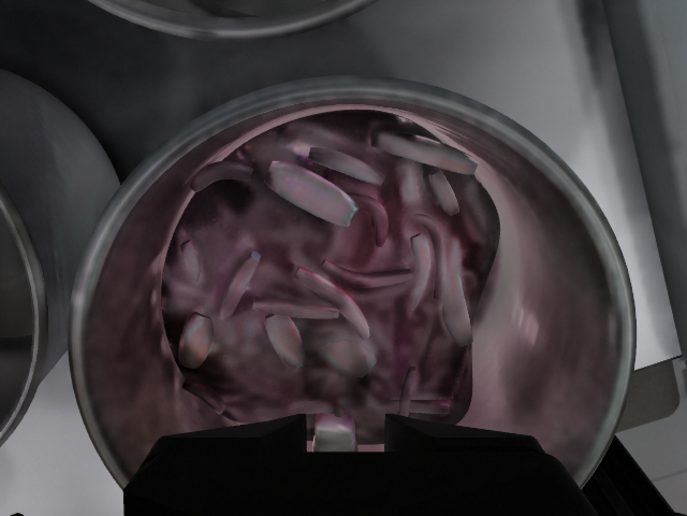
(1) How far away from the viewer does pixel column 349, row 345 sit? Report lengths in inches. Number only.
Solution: 7.1
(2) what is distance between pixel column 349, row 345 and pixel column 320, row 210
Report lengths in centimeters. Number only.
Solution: 4.6
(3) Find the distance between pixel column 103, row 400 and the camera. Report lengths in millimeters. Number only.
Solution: 153
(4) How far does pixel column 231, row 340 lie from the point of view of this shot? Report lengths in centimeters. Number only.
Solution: 18.4
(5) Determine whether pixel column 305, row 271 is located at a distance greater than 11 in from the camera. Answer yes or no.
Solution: No.
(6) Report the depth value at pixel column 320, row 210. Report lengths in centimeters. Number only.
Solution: 15.7
